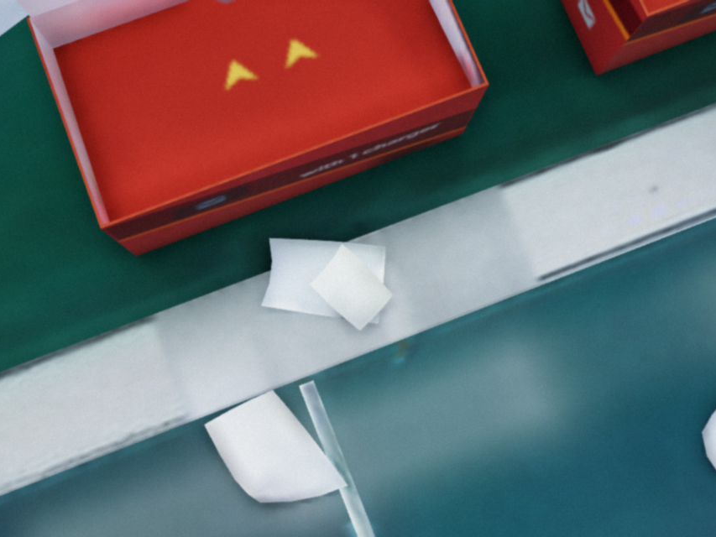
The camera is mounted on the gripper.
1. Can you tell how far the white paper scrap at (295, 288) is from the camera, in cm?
around 31 cm
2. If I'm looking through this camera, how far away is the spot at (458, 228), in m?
around 0.31 m
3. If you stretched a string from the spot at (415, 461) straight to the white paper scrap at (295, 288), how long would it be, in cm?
around 8 cm
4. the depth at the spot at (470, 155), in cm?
around 33 cm
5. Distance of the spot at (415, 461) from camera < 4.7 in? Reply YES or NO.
NO
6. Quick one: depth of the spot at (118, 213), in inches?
around 11 in
